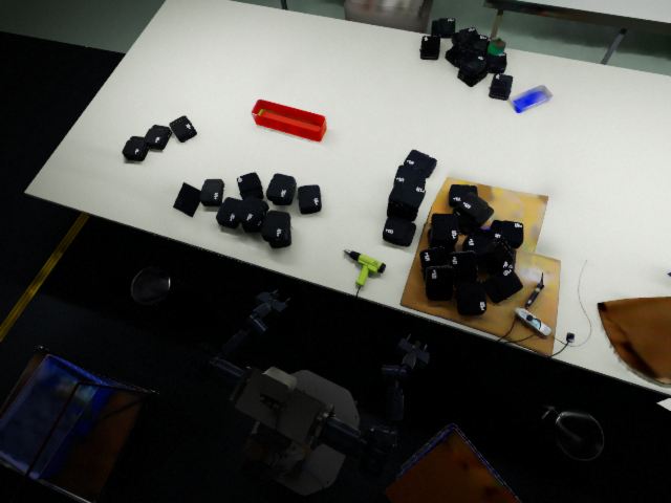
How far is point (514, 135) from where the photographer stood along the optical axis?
105.70 inches

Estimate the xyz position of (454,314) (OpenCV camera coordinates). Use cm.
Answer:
(63.6, 33.9, 223.6)

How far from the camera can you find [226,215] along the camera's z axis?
2.526 m

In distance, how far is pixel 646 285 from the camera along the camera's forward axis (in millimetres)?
2225

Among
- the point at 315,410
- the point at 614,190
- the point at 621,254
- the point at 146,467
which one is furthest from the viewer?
the point at 146,467

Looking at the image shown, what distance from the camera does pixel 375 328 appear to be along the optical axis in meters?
2.978

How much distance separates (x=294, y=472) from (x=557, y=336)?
156.8 centimetres

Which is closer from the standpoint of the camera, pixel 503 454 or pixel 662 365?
pixel 662 365

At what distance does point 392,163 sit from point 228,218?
3.555 feet

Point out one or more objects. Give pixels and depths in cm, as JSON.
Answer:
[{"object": "black case", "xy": [398, 228], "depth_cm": 239.6}, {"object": "brown sheet", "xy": [496, 326], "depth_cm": 219.4}, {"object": "red bin", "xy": [277, 116], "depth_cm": 289.9}]

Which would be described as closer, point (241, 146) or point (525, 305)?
point (525, 305)

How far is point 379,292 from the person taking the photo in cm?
232.3

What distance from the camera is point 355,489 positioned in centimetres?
257.7

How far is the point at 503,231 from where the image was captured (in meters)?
2.332

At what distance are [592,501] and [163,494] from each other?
2.613 metres

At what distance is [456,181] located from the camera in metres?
2.573

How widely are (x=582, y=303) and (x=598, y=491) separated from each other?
47.46 inches

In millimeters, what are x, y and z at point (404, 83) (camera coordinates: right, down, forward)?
(483, -1182, 2939)
